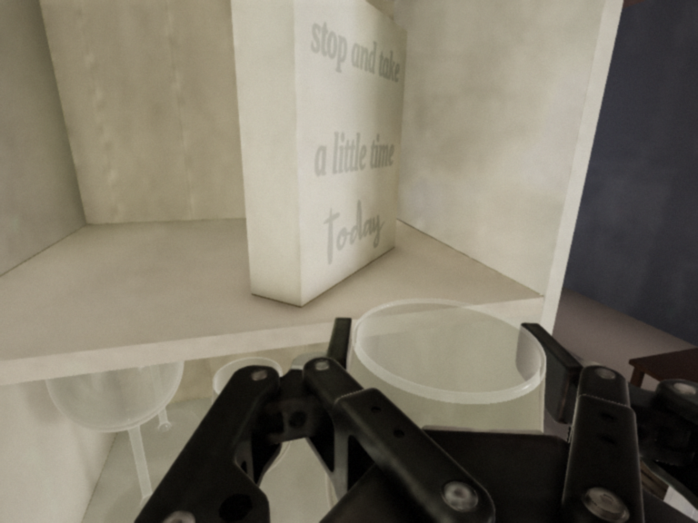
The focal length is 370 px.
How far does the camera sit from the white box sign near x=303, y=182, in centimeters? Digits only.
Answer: 19.6
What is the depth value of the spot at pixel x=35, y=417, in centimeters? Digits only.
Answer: 28.3
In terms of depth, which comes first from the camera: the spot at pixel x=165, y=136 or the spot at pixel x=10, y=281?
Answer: spot at pixel x=10, y=281
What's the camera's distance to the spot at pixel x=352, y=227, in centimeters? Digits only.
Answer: 25.5
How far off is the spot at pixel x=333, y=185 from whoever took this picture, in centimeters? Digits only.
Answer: 22.4
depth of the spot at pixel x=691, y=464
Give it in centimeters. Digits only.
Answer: 10.8
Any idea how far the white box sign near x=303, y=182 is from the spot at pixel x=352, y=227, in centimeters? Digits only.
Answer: 6.7
